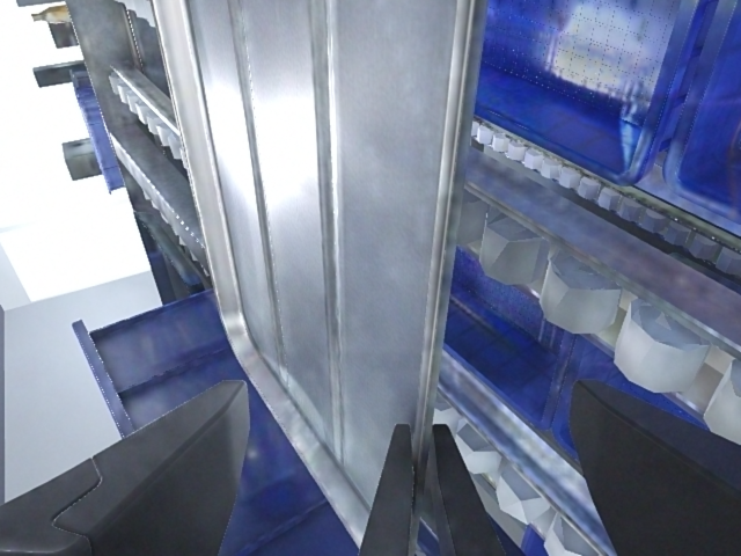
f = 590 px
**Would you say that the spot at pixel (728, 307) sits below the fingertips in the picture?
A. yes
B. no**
B

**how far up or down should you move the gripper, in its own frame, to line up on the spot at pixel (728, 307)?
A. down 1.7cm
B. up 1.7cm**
A

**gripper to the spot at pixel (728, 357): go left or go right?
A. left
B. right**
B

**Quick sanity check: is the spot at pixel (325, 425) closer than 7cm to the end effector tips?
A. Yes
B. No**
B

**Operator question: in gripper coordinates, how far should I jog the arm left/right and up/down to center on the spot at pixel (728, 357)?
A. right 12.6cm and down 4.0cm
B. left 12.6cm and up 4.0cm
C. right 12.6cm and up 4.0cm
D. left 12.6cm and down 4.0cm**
A

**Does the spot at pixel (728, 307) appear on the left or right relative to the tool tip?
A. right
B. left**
A

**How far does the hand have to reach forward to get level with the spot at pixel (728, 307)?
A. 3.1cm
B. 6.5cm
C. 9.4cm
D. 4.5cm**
C

